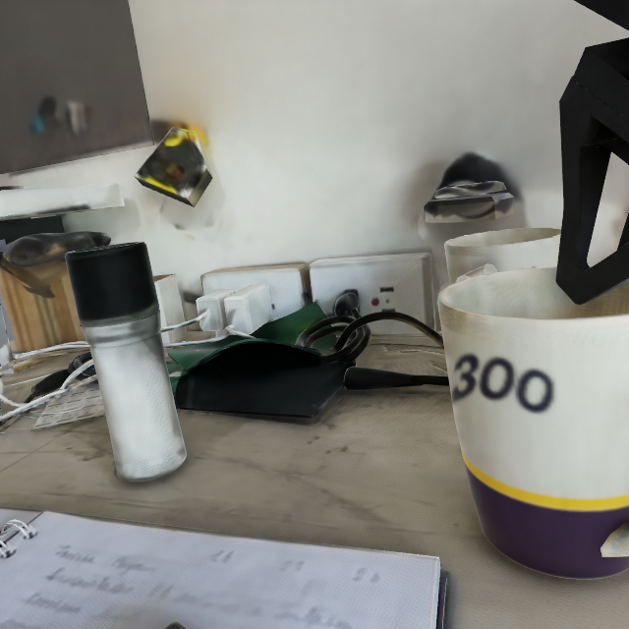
Need the farther of the white black-capped container near (158, 436) and the dark grey elongated ornament near (36, 253) from the camera.
Answer: That would be the dark grey elongated ornament.
From the camera, how far is point (417, 314), in inches?
Answer: Depth: 19.9 in.
Could you estimate how far the black power cord near (359, 335) is from the camera, in inches?
Answer: The black power cord near (359, 335) sits about 17.1 in away.
